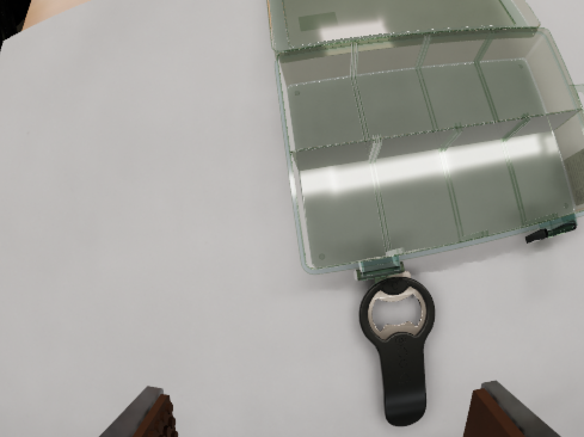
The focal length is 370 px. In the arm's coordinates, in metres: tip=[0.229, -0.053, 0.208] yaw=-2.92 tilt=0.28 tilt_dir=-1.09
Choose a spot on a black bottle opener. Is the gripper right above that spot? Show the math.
Black bottle opener: pixel (409, 343)
Where the gripper would land: (328, 336)
Offset right in the image ≈ 0.047 m
Offset up in the image ≈ -0.004 m
Image right, in the arm's axes = (cos(yaw), sin(yaw)) = (cos(-2.92), sin(-2.92)) = (-0.976, -0.220)
Image up, in the arm's axes = (-sin(yaw), cos(yaw)) = (0.220, -0.976)
Move = offset right × image right + offset up × image up = 0.047 × (-0.976, -0.220) + (-0.004) × (0.220, -0.976) = (-0.047, -0.006) m
New position = tip + move = (0.229, -0.053) + (-0.047, -0.006) = (0.182, -0.059) m
Length of the move = √((-0.047)² + (-0.006)²) = 0.047 m
Lined up (within 0.02 m)? 0.047 ≥ 0.02, so no
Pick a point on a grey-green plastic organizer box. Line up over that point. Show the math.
Grey-green plastic organizer box: pixel (394, 99)
Where the gripper would land: (328, 336)
Offset right in the image ≈ 0.047 m
Offset up in the image ≈ 0.153 m
Image right, in the arm's axes = (cos(yaw), sin(yaw)) = (cos(-2.92), sin(-2.92)) = (-0.976, -0.220)
Image up, in the arm's axes = (-sin(yaw), cos(yaw)) = (0.220, -0.976)
Move = offset right × image right + offset up × image up = 0.047 × (-0.976, -0.220) + 0.153 × (0.220, -0.976) = (-0.012, -0.160) m
New position = tip + move = (0.229, -0.053) + (-0.012, -0.160) = (0.217, -0.213) m
Length of the move = √((-0.012)² + (-0.160)²) = 0.160 m
Lined up to begin with (within 0.02 m)? 0.160 ≥ 0.02, so no
